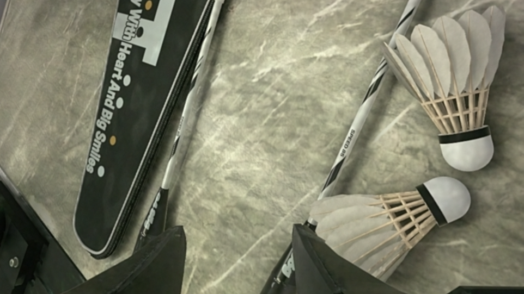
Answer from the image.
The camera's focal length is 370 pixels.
I need the approach-axis distance from the fingertips to the badminton racket at (158, 211). Tell me briefly.
Answer:
About 131 millimetres.
What's the distance between the gripper's fingertips and the black racket bag at (148, 56)? Tell me briefly.
Answer:
Something like 296 millimetres.
Looking down the gripper's axis, how far ahead of the tips is the point at (187, 86)? Tell me briefly.
Answer:
Approximately 230 millimetres.
Must the jaws be moved left so they line up with the badminton racket at (158, 211)?
Answer:
Yes.
